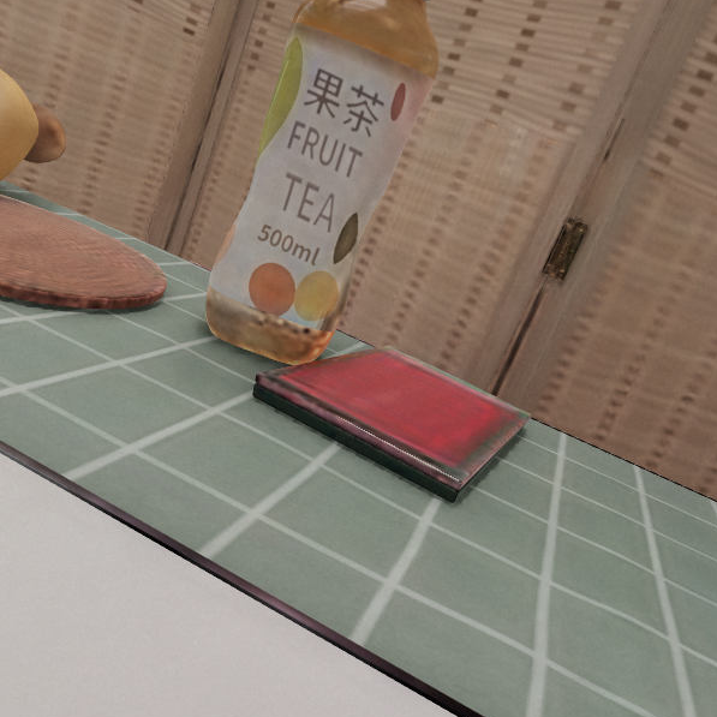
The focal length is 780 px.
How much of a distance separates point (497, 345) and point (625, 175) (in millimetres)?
176

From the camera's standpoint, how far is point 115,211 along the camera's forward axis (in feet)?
3.138

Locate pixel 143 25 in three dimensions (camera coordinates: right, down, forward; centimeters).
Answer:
(-24.5, -37.6, 89.2)

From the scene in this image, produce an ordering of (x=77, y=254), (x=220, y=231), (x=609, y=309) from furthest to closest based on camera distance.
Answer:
(x=220, y=231) > (x=609, y=309) > (x=77, y=254)

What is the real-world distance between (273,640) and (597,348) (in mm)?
625

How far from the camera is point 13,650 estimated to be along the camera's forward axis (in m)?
0.115

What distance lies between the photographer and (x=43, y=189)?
2.968ft

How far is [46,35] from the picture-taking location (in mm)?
847

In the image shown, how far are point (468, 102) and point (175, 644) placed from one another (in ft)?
2.280

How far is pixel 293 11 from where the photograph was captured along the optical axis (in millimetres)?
885

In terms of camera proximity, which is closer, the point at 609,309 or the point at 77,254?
the point at 77,254

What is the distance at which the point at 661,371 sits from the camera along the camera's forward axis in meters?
0.734

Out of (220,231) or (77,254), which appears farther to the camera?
(220,231)

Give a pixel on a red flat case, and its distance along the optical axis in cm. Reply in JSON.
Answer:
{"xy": [359, 400], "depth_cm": 29.5}

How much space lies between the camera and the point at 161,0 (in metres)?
0.892

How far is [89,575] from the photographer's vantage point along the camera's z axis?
13.9 cm

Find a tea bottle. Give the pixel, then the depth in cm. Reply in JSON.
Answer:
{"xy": [314, 203], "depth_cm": 31.3}

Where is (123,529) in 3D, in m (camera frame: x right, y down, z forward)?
(-0.049, 0.035, 0.157)

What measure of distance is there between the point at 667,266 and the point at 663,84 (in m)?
0.150
